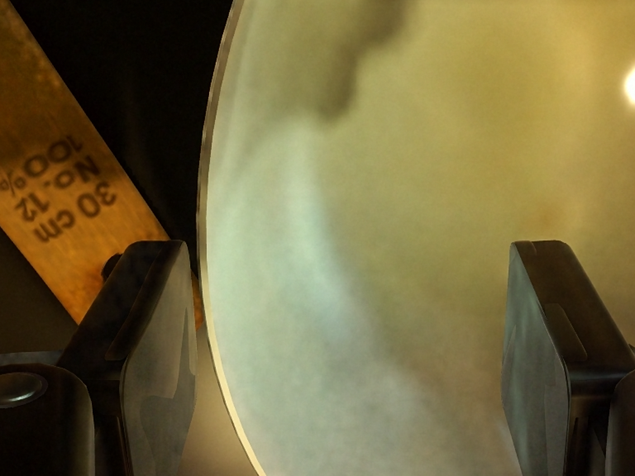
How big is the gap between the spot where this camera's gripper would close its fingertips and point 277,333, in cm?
4.4

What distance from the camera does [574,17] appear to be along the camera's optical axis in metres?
0.213

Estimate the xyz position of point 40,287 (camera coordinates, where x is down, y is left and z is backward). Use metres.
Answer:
(0.009, 0.049, -0.180)

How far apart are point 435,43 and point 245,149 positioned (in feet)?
0.204

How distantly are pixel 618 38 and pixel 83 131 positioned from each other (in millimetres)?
118

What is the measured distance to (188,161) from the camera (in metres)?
0.187

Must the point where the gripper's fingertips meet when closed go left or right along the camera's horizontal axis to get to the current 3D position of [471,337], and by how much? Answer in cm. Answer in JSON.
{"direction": "right", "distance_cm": 2.9}

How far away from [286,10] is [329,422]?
70 millimetres

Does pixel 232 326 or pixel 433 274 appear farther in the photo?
pixel 433 274

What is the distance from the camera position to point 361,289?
0.198m

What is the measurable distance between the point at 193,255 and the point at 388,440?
5.1cm

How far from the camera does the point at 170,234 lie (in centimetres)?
18.9

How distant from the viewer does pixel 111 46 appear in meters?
0.173

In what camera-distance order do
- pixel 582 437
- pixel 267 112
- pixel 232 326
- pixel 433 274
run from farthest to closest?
pixel 433 274, pixel 267 112, pixel 232 326, pixel 582 437

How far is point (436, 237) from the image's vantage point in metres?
0.213

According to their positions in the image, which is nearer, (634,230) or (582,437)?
(582,437)

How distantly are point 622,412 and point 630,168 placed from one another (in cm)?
15.8

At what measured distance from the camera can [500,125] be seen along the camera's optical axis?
21.6 cm

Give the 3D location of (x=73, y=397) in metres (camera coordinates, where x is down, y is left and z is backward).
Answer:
(0.012, 0.019, -0.077)

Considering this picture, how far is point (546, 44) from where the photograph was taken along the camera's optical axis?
0.702ft

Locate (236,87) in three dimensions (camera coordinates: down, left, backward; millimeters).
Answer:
(-21, 11, -140)

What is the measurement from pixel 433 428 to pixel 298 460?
0.158 feet

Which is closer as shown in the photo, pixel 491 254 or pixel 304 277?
pixel 304 277

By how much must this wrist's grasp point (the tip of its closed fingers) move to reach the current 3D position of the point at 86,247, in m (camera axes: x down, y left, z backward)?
(-0.007, 0.044, -0.048)

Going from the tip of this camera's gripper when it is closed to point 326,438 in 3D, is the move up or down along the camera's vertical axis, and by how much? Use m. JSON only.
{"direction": "down", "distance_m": 0.025}

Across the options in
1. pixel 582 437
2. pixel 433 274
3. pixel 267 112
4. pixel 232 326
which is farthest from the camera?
pixel 433 274

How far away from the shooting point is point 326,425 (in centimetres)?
17.2
